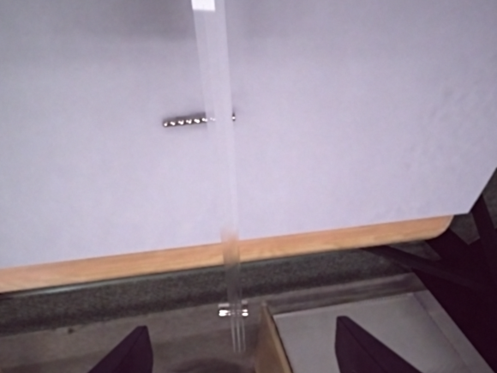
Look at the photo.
Question: Align with point x=425, y=28: left or right?
Answer: Right.

Question: Say whether I should move up or down, in my camera's view, to point at point x=353, y=9.
Answer: Up.

Question: Does pointing the jaws straight at point x=425, y=28 require an upward or a downward shift in the gripper camera image?
Answer: Up.

Question: Could you estimate how far point x=425, y=28 is from the camera (cm)? A rough figure will do.
Answer: 33 centimetres.

